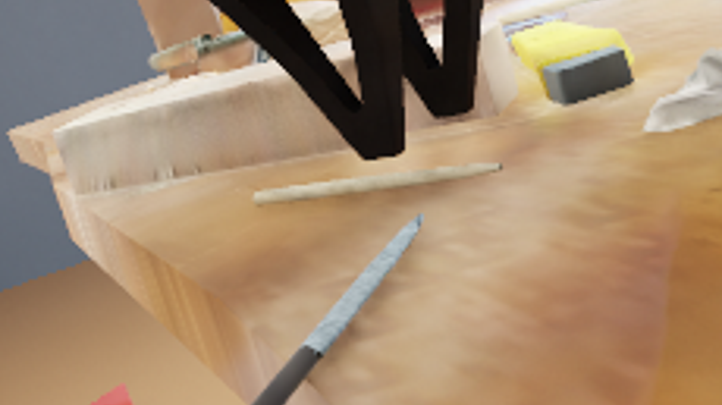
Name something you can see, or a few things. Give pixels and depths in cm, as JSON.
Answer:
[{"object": "thin light stick", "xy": [346, 189], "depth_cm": 35.4}, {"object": "light flat wooden board", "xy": [252, 111], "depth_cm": 46.0}]

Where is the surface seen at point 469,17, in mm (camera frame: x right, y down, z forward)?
(31, -53, 333)

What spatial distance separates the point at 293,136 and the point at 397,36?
0.153 m

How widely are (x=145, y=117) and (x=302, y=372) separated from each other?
1.013ft

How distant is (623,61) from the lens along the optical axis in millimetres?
372

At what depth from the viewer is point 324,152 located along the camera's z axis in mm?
443

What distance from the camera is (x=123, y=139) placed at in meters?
0.517

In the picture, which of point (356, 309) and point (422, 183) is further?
point (422, 183)

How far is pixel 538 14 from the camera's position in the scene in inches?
26.19

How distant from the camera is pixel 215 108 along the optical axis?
47.4 centimetres

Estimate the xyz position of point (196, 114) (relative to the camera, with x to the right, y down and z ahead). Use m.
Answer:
(-0.066, -0.036, 0.482)

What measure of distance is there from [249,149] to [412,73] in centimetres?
13.1

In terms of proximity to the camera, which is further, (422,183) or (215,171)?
(215,171)

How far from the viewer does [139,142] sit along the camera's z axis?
51.1 cm

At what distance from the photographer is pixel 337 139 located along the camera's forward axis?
1.434 feet

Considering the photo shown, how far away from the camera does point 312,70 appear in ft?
1.047
